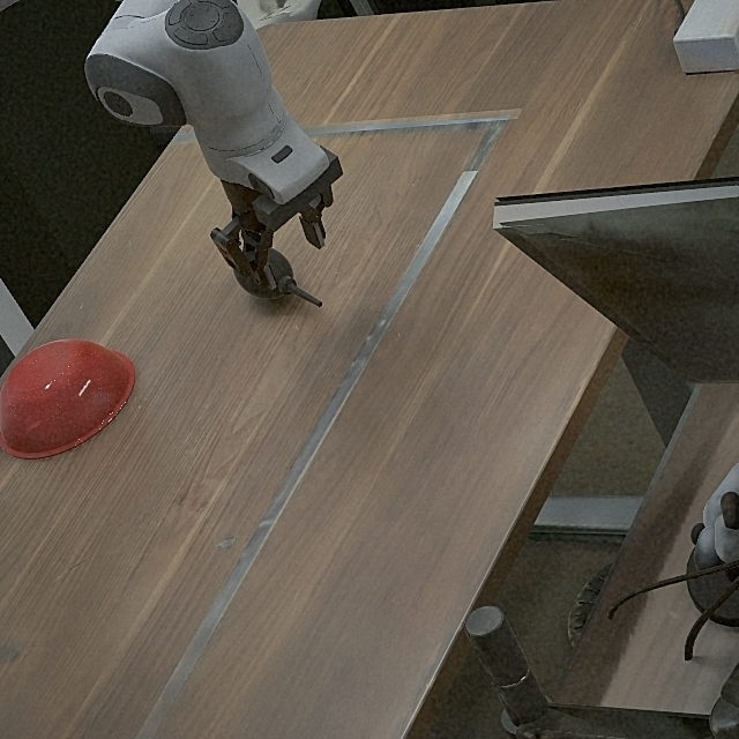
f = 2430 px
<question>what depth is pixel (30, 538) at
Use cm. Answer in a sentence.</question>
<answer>From the viewpoint of this photo, pixel (30, 538) is 242 cm away.</answer>
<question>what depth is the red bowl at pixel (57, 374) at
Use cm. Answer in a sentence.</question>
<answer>From the viewpoint of this photo, the red bowl at pixel (57, 374) is 252 cm away.</answer>
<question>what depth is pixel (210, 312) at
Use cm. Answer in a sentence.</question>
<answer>From the viewpoint of this photo, pixel (210, 312) is 259 cm away.</answer>
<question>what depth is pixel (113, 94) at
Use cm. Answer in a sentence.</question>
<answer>From the viewpoint of this photo, pixel (113, 94) is 226 cm away.</answer>
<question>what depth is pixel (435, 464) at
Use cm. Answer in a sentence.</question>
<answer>From the viewpoint of this photo, pixel (435, 464) is 225 cm away.</answer>
